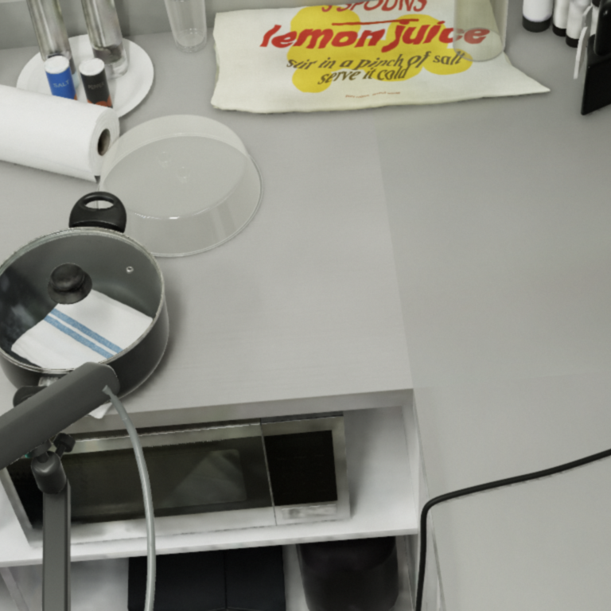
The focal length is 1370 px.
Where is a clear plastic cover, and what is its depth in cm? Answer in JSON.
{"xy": [163, 158], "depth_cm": 204.4}
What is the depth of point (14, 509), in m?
2.100
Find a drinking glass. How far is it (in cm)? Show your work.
Pixel: (191, 25)
Endpoints: (171, 26), (205, 24)
Apparent size = √((205 - 171)² + (26 - 24)²) = 34 px
True size ≈ 5.7 cm
Distance = focal length · true size / apparent size = 1370 · 5.7 / 34 = 229.7 cm
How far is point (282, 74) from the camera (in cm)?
220.3
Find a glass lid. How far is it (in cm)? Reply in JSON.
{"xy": [83, 302], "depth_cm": 177.9}
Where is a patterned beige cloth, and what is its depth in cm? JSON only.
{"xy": [289, 73], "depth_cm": 220.3}
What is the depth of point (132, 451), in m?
1.985
